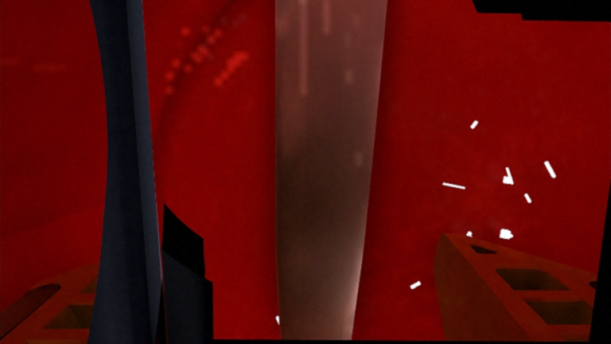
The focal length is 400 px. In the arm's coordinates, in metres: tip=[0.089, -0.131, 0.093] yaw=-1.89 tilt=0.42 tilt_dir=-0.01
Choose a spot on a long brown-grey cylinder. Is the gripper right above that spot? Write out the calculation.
Long brown-grey cylinder: at (317, 127)
Spot straight below the gripper: (321, 239)
Error right in the image ≈ -0.001 m
Error up in the image ≈ 0.032 m
Image right, in the arm's axes = (cos(yaw), sin(yaw)) = (cos(-1.89), sin(-1.89)) = (-0.314, -0.949)
Image up, in the arm's axes = (-sin(yaw), cos(yaw)) = (0.949, -0.314)
Move = error right × image right + error up × image up = -0.001 × (-0.314, -0.949) + 0.032 × (0.949, -0.314) = (0.031, -0.009) m
Target = tip + move = (0.089, -0.131) + (0.031, -0.009) = (0.120, -0.140) m
Distance to move = √(0.031² + (-0.009)²) = 0.032 m
Lined up (within 0.02 m)? 0.032 ≥ 0.02, so no
